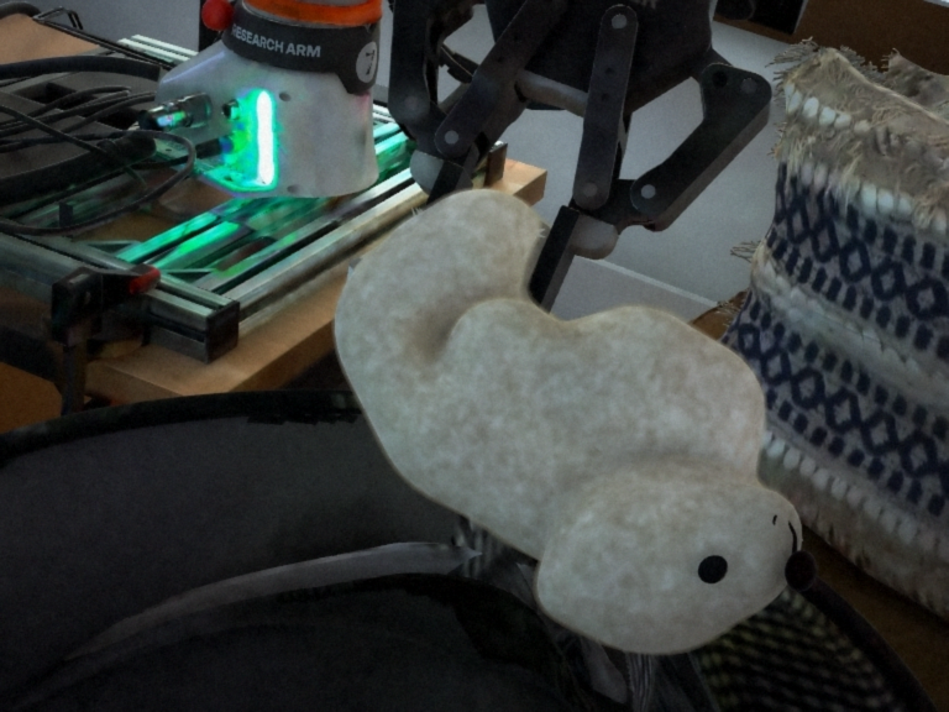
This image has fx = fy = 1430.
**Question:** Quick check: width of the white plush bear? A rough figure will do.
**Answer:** 0.09 m

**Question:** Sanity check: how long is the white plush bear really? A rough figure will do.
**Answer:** 0.16 m

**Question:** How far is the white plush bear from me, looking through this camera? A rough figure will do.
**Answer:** 0.39 m

